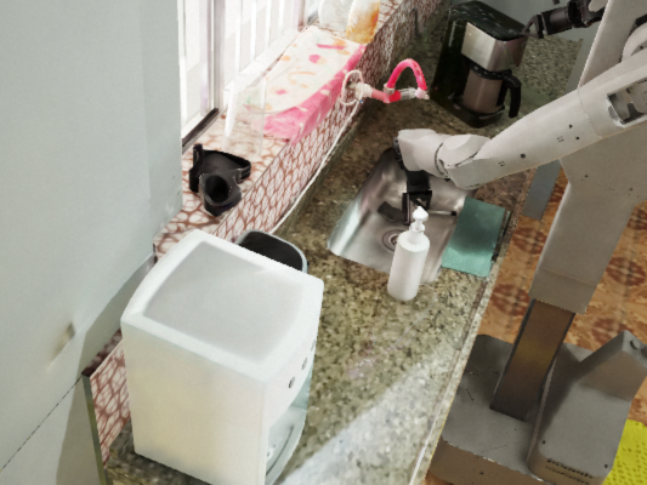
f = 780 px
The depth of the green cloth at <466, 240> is 2.07m.
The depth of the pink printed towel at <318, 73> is 2.07m.
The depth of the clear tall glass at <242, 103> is 1.67m.
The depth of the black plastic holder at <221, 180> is 1.65m.
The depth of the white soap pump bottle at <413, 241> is 1.78m.
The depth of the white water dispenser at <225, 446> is 1.35m.
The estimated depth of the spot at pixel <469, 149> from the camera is 1.72m.
